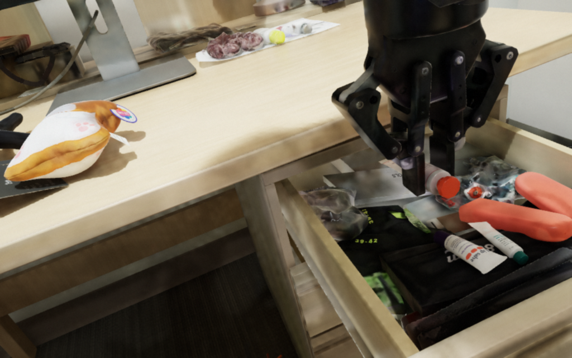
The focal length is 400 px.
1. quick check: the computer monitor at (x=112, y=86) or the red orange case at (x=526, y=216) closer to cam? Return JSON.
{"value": "red orange case"}
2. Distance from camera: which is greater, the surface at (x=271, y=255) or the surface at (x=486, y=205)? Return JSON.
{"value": "surface at (x=271, y=255)"}
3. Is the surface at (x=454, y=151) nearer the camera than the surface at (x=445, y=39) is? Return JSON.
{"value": false}
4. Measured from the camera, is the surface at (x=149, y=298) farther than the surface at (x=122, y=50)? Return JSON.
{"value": true}
